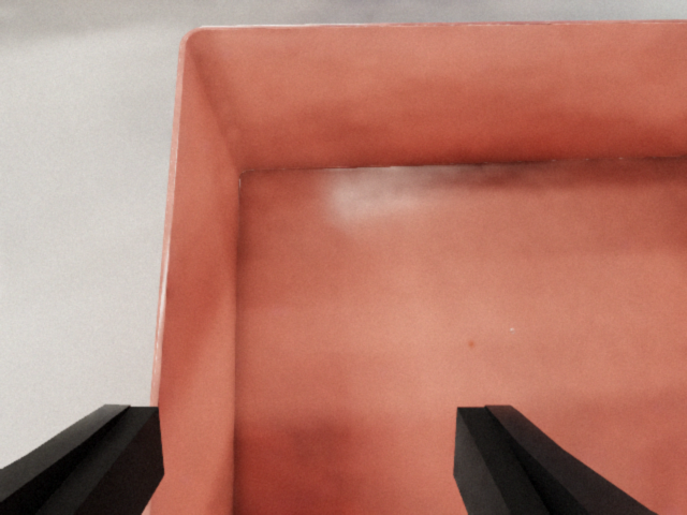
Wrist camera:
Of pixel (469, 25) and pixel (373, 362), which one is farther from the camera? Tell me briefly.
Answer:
That's pixel (373, 362).
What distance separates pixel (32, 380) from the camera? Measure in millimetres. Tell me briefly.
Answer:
The camera is 247 mm from pixel (32, 380).
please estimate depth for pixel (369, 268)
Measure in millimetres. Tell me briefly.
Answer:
The camera is 276 mm from pixel (369, 268).
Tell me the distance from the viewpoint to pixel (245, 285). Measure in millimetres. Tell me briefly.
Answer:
I'd estimate 269 mm.
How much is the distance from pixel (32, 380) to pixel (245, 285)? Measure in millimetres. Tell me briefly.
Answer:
They're about 116 mm apart.
